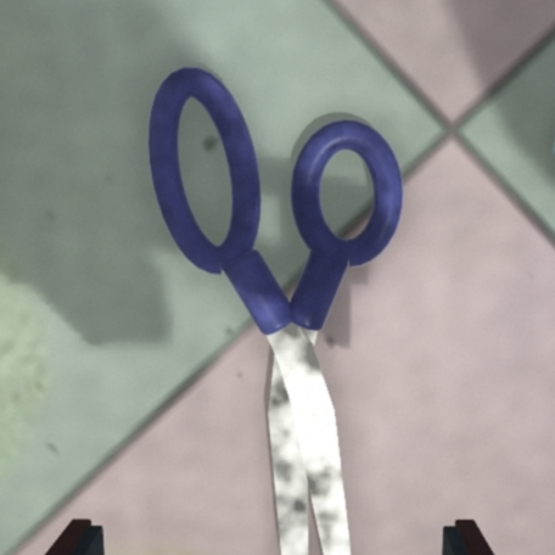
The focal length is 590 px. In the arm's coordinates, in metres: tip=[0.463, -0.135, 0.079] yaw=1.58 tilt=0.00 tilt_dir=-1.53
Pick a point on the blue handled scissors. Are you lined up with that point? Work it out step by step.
Blue handled scissors: at (292, 463)
Going straight down, the gripper lands at: (286, 420)
Offset right in the image ~ 0.003 m
Offset up in the image ~ -0.016 m
Image right, in the arm's axes = (cos(yaw), sin(yaw)) = (cos(1.58), sin(1.58)) = (-0.009, 1.000)
Image up, in the arm's axes = (-sin(yaw), cos(yaw)) = (-1.000, -0.009)
Move = offset right * image right + offset up * image up = 0.003 * (-0.009, 1.000) + (-0.016) * (-1.000, -0.009) = (0.016, 0.003) m
New position = tip + move = (0.463, -0.135) + (0.016, 0.003) = (0.479, -0.132) m
Distance to move = sqrt(0.016**2 + 0.003**2) = 0.016 m
Lined up (within 0.02 m)? 0.016 < 0.02, so yes
